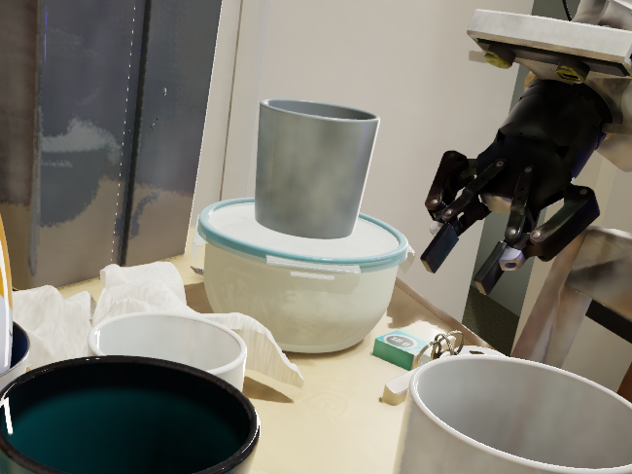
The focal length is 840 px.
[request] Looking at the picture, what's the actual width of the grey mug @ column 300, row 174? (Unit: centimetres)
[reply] 8.2 cm or so.
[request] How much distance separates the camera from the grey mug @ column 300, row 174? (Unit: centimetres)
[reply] 59.4 cm from the camera.
